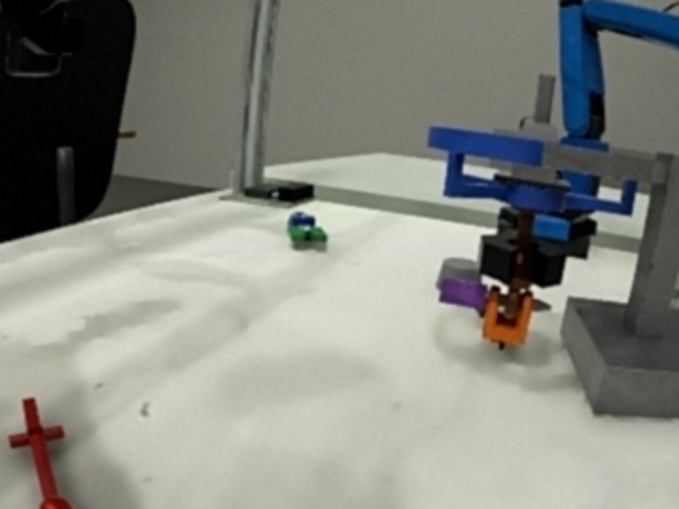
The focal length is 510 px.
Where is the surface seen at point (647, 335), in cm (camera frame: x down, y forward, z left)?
(4.3, 22.5, -15.5)

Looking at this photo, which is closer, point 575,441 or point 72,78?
point 575,441

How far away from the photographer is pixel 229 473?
166 millimetres

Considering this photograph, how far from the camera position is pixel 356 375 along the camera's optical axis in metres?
0.24

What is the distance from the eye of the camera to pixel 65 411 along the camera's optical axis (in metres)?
0.19

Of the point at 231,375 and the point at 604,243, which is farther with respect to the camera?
the point at 604,243

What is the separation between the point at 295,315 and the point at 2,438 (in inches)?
7.19

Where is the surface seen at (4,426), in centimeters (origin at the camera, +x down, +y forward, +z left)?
(6.8, 16.9, 13.6)

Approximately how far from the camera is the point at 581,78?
0.43m

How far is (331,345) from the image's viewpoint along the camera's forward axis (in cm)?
27.0

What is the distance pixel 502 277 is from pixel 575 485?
0.329 feet

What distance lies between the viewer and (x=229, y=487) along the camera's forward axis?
0.16 m

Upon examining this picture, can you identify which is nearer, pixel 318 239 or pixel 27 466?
pixel 27 466

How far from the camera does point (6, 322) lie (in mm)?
253

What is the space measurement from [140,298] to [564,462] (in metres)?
0.26

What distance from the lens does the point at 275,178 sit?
851mm

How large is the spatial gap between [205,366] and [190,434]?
55 millimetres
